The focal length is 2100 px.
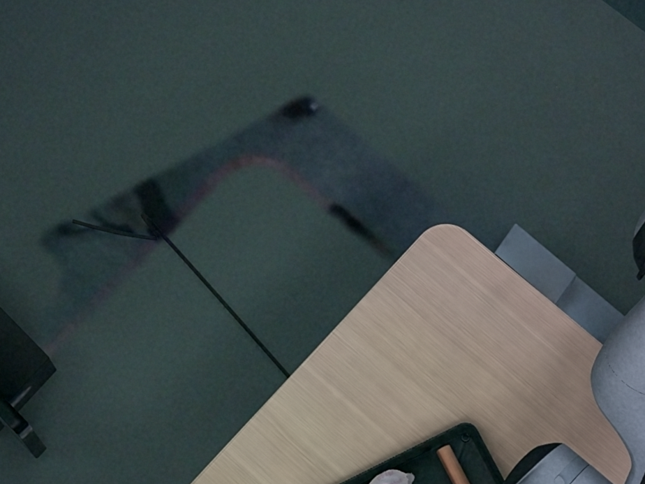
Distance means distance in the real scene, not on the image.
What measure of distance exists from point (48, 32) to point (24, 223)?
1.352 feet

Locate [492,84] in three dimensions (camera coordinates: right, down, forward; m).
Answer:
(0.343, -0.319, 4.235)

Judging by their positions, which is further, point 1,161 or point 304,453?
point 1,161

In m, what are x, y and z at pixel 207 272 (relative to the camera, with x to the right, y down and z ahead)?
(-0.226, 0.059, 4.133)

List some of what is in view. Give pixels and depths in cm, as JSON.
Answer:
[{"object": "brown rolling pin", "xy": [460, 479], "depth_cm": 323.5}]

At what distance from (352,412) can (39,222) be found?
1111mm

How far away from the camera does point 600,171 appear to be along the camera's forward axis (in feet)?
13.682

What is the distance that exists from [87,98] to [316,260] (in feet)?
1.903

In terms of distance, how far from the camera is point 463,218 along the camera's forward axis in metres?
4.150

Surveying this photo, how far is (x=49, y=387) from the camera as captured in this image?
407.3 cm

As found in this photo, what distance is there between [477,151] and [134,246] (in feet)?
2.325

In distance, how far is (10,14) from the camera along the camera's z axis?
14.161 ft

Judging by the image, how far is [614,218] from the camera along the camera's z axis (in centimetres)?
413.9

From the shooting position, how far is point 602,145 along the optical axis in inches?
164.83

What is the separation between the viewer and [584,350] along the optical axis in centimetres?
331.9

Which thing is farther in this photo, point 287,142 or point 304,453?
point 287,142

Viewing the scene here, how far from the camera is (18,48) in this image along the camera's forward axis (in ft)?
14.083

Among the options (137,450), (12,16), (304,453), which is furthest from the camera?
(12,16)
